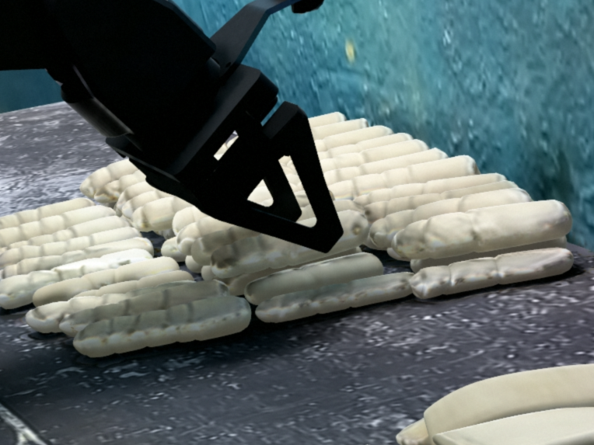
* **distance camera to the dough roll at (540, 222):** 96.3 centimeters.
* **pixel (75, 82) distance from lens:** 90.4 centimeters.
* **pixel (62, 267) depth estimate:** 101.4 centimeters.
* **depth of pixel (496, 65):** 105.4 centimeters.
